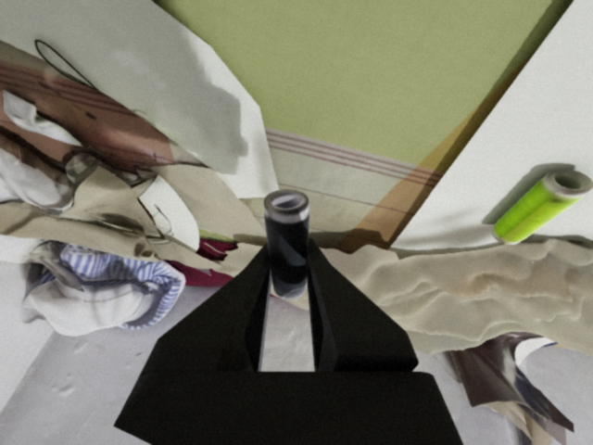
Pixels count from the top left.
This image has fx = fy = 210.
Guess how far the black thread spool at pixel <295, 209> is from the lens. [centimeters] Answer in JSON. -> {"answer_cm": 9.2}
Guess how far the crumpled cloth at pixel <99, 307> is from the lens. [centimeters] Answer in JSON. -> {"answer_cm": 26.5}
Guess how far the flat beige fabric scrap at pixel <225, 210> is from the lens. [centimeters] Answer in JSON. -> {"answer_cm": 22.3}
Guess how far the neon green thread spool at pixel <574, 184> is from the lens. [centimeters] Answer in JSON. -> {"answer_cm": 13.3}
Guess how far the crumpled beige fabric scrap at pixel <100, 224> is from the lens. [centimeters] Answer in JSON. -> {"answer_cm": 23.7}
Guess how far the point at <576, 349> is from the lens. [centimeters] Answer in JSON. -> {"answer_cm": 30.2}
How far away from the viewer does the point at <288, 91> sit? [centimeters] Answer in JSON. -> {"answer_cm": 11.8}
The point at <587, 196> or the point at <472, 277>, which one's closer? Answer in JSON. -> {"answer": "point at <587, 196>"}
